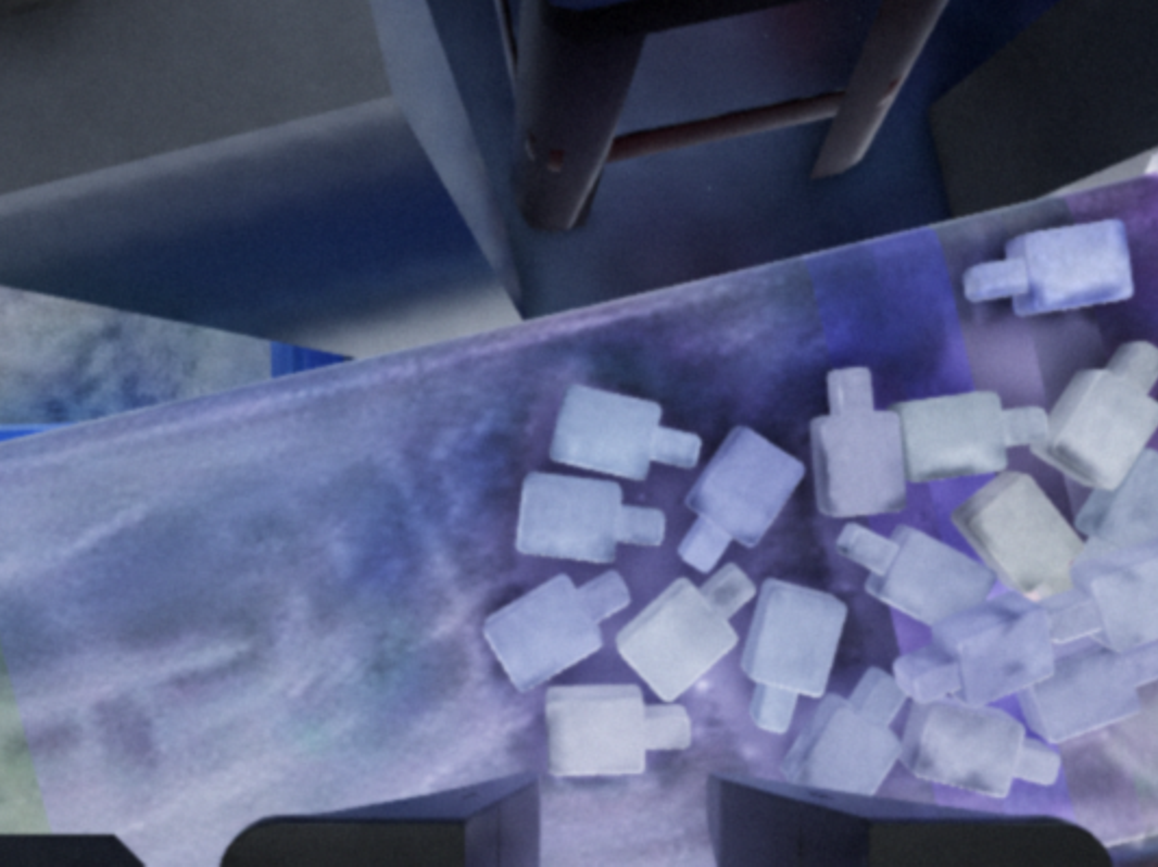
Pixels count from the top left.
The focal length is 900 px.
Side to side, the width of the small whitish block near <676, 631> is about 1.9 cm.
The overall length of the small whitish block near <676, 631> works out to 3.2 cm.
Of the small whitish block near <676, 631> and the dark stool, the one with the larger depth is the dark stool.
